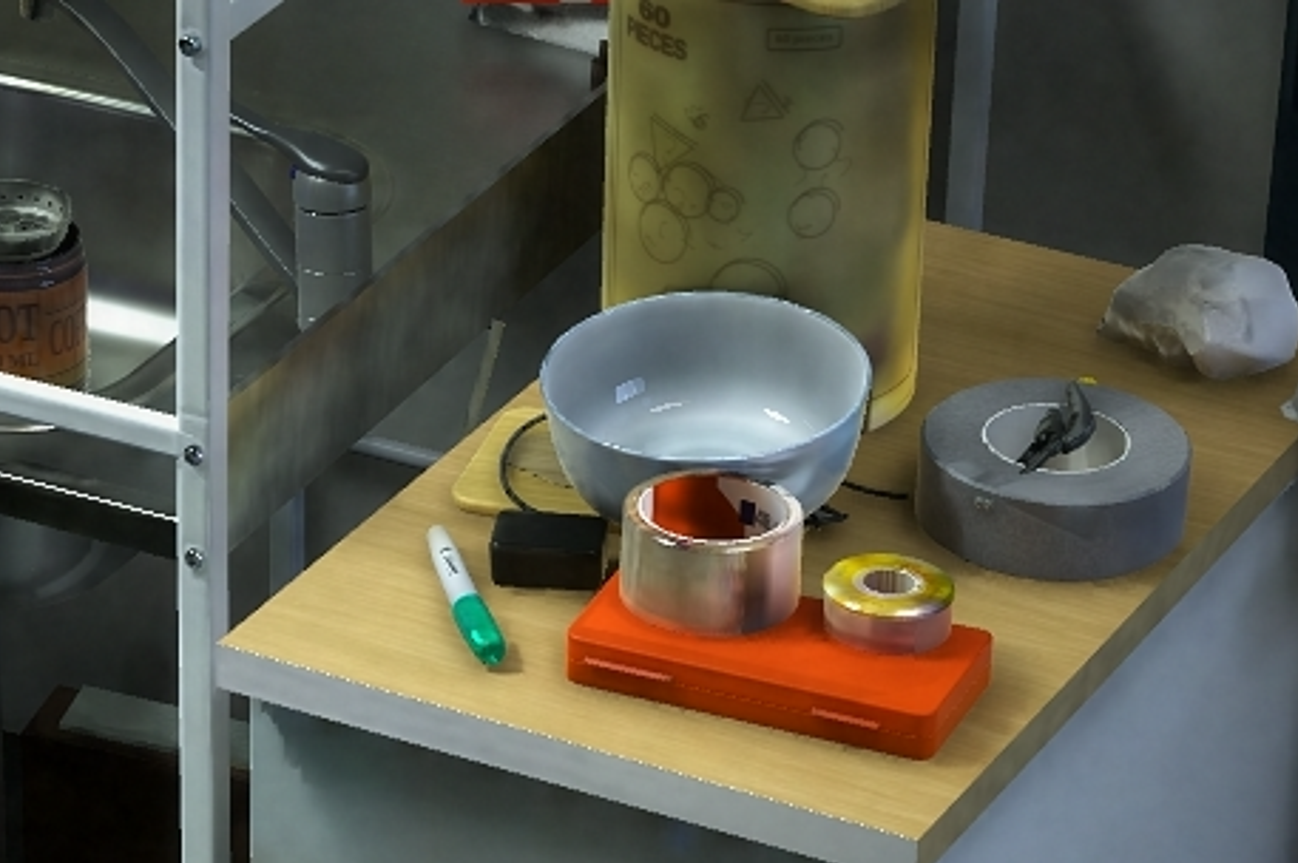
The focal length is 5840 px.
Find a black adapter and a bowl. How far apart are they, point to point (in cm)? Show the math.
Black adapter: at (546, 543), depth ≈ 303.3 cm
Bowl: at (688, 376), depth ≈ 315.2 cm
Offset across the image ≈ 12.6 cm
Depth offset = 315.2 − 303.3 = 11.9 cm
Straight-line distance = √(offset across the image² + depth offset²) = √(12.6² + 11.9²) = 17.3 cm
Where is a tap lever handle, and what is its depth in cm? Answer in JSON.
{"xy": [302, 154], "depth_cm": 327.1}
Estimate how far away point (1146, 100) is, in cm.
403.5
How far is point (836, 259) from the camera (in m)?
3.132
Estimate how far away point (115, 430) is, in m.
3.096
